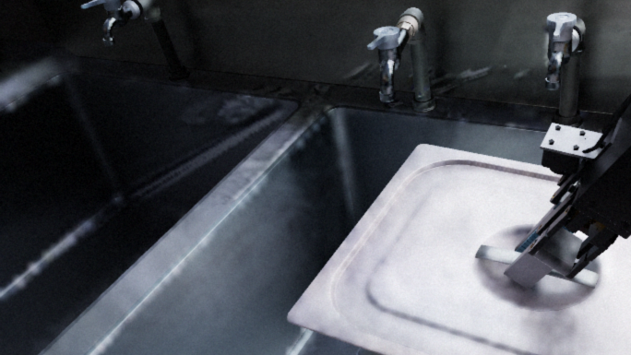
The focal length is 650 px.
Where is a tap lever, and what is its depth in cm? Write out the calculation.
Pixel: (557, 27)
Endpoints: (561, 12), (561, 41)
Size in pixels = 41 - 12 = 29 px
True size ≈ 3.1 cm
Distance = focal length * true size / size in pixels = 650 * 3.1 / 29 = 69.5 cm
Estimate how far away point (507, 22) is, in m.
0.798
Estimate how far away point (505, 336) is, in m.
0.472
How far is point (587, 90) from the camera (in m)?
0.805
